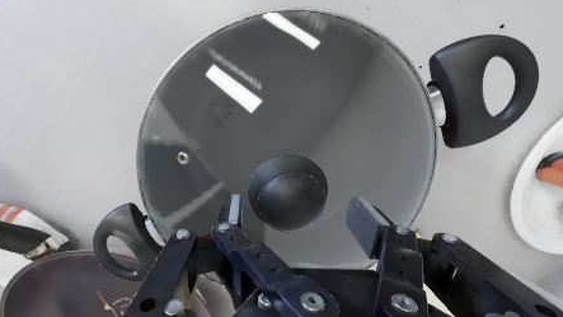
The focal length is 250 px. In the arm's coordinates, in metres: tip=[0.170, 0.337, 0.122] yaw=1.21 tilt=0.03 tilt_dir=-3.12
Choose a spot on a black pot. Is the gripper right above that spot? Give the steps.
Black pot: at (470, 59)
Going straight down, the gripper lands at: (288, 190)
Gap right in the image ≈ 0.124 m
Gap up in the image ≈ 0.095 m
Image right, in the arm's axes = (cos(yaw), sin(yaw)) = (cos(1.21), sin(1.21)) = (0.353, 0.936)
Image up, in the arm's axes = (-sin(yaw), cos(yaw)) = (-0.936, 0.353)
Move = gap right * image right + gap up * image up = 0.124 * (0.353, 0.936) + 0.095 * (-0.936, 0.353) = (-0.045, 0.150) m
Target = tip + move = (0.170, 0.337) + (-0.045, 0.150) = (0.125, 0.487) m
Distance to move = sqrt((-0.045)^2 + 0.150^2) = 0.157 m
Lined up (within 0.02 m)? 0.157 >= 0.02, so no
